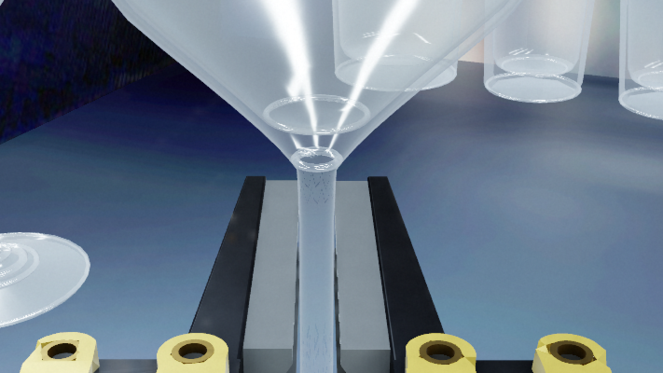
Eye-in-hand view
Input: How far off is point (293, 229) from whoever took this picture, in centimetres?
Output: That's 17.7 cm.
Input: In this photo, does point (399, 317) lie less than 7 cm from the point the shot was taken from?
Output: no
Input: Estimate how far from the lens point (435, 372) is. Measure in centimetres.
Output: Its depth is about 12.3 cm.
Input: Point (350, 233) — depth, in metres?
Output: 0.175 m from the camera.
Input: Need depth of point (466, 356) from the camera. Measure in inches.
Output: Depth: 5.0 in.
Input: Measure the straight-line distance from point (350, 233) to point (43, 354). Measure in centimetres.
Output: Straight line: 6.7 cm.
